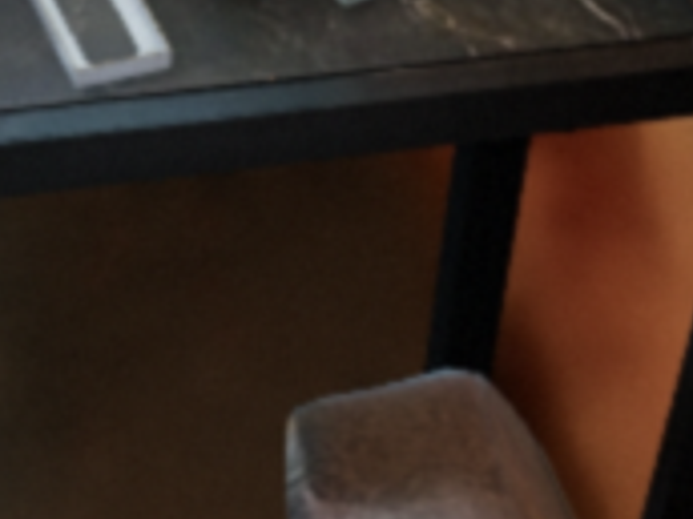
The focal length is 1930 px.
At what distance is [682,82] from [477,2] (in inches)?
5.72

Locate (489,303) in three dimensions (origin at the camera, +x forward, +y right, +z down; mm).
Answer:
(1412, 104, 32)

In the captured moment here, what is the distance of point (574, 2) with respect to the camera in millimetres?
1287

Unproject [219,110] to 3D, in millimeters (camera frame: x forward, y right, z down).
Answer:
(1185, -78, -92)

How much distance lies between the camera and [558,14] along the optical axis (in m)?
1.277

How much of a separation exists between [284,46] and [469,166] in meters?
0.165

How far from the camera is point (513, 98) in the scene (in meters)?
1.228

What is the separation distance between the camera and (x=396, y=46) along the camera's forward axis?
1.242 m

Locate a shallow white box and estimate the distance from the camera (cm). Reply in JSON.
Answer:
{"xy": [114, 30], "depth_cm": 123.5}

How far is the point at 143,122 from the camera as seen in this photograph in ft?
3.848

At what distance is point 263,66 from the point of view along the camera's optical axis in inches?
48.00

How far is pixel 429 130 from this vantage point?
4.035 ft

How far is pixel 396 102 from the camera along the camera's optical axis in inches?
47.47
